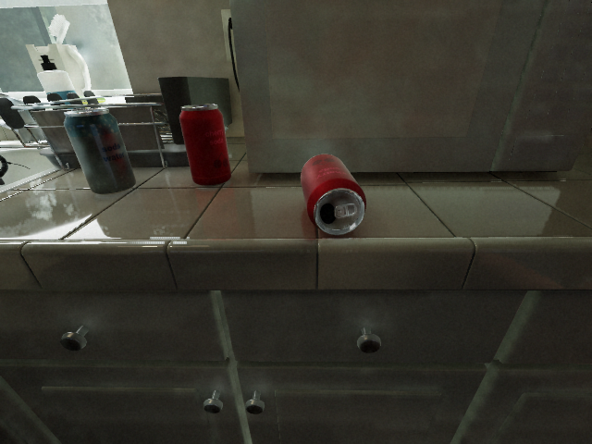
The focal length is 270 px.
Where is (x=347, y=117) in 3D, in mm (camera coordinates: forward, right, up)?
(413, 78, 159)

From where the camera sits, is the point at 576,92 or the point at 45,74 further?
the point at 45,74

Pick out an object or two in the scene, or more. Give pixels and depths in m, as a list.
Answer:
- grey metal dish rack (131, 117): 0.489 m

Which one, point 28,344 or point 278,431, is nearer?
point 28,344

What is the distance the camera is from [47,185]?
1.585 ft

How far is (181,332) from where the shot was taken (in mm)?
365

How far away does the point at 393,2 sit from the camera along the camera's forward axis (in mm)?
344

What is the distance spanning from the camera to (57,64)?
94.6 centimetres

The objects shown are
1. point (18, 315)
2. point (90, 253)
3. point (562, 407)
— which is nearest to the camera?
point (90, 253)

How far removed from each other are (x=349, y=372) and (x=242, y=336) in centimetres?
16.6

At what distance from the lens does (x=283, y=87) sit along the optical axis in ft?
1.308

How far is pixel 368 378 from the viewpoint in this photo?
403 millimetres

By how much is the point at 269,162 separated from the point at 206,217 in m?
0.153

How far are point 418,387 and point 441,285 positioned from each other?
0.213 m

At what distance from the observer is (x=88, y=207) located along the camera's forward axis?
39.6 centimetres

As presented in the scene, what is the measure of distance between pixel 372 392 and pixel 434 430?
0.543ft

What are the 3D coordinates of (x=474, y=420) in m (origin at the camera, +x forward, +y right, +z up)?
(0.450, 0.296, -0.328)

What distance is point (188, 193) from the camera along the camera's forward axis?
433 mm
